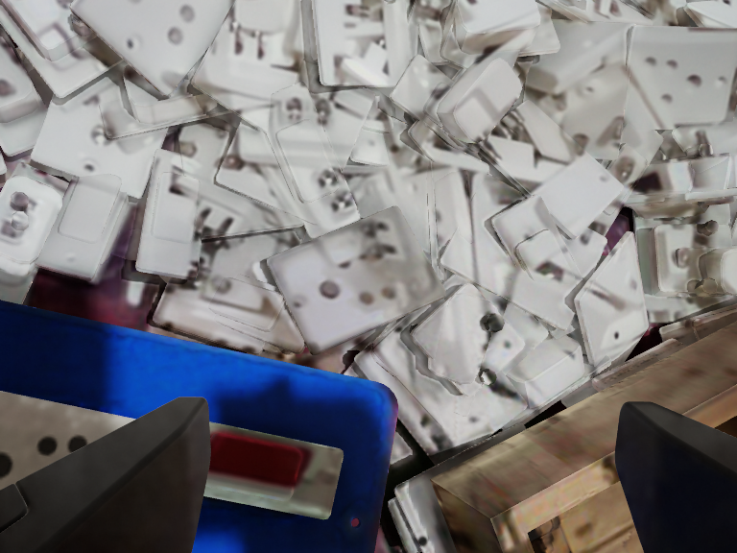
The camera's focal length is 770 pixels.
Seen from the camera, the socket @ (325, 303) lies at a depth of 28.7 centimeters.
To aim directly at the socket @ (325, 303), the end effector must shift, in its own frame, down.
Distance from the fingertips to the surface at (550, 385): 20.4 centimeters.
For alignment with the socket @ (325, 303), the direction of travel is left.
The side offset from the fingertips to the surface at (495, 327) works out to 4.2 centimeters right.
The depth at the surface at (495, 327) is 28.2 centimeters.
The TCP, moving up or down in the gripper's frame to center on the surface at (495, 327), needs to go 4.6 centimeters down.
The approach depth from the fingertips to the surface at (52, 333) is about 13.5 centimeters.
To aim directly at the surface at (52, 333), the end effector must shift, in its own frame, down.
